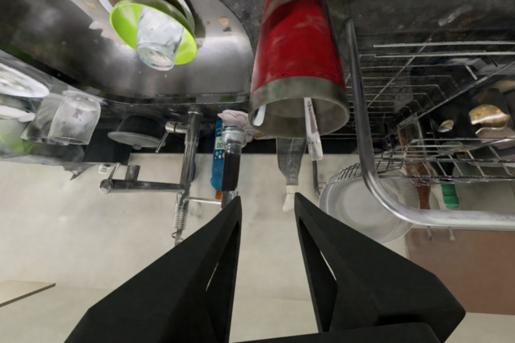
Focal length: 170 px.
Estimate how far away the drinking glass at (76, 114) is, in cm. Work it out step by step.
Physical size ≈ 13.2 cm
Edges: (67, 143), (83, 95)
Apparent size = √((83 - 67)² + (143 - 95)²) = 51 px
Distance = focal length · physical size / apparent size = 170 · 13.2 / 51 = 44.0 cm
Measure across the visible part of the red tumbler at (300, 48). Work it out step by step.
Physical size ≈ 7.4 cm
Edges: (256, 48), (338, 48)
Apparent size = 338 - 256 = 82 px
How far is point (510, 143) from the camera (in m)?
0.325
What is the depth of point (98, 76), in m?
0.471
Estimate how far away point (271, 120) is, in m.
0.205
